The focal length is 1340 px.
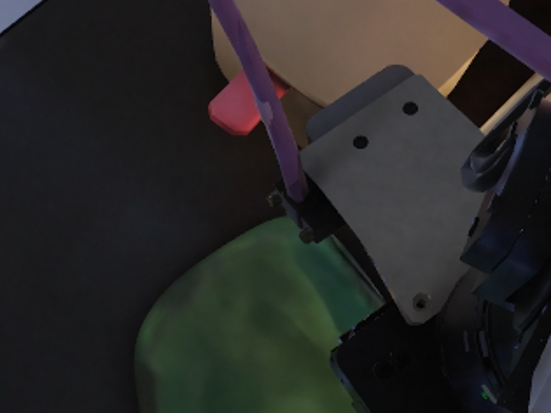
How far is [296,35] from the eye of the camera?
1.711ft

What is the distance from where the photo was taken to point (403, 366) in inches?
15.99

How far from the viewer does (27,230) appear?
0.552m

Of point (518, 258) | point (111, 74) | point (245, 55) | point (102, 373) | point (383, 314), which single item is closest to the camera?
point (518, 258)

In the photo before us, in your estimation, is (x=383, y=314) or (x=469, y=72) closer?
(x=383, y=314)

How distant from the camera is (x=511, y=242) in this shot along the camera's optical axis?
0.257m

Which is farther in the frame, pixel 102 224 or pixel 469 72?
pixel 469 72

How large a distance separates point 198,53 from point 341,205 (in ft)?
0.621

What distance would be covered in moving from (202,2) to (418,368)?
24.6 centimetres

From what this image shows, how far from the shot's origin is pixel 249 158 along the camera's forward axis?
0.572 meters

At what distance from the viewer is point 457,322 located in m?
0.383

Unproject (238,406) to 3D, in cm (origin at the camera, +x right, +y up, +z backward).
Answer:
(-1.4, -7.8, -52.8)

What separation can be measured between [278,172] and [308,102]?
0.055 m

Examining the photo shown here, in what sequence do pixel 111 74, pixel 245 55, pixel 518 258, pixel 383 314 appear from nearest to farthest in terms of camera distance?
pixel 518 258
pixel 245 55
pixel 383 314
pixel 111 74

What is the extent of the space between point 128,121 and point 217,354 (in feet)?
0.361

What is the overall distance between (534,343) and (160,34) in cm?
37.5

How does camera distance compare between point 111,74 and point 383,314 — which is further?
point 111,74

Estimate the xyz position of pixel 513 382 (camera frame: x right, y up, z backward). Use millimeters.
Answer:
(43, -32, -246)

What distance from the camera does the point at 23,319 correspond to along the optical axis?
539 mm

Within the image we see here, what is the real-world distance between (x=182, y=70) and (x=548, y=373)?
37.9 cm

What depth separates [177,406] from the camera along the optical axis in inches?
20.69

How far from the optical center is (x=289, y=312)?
543 millimetres

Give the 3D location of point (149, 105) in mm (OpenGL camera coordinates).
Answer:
(-54, 43, -576)
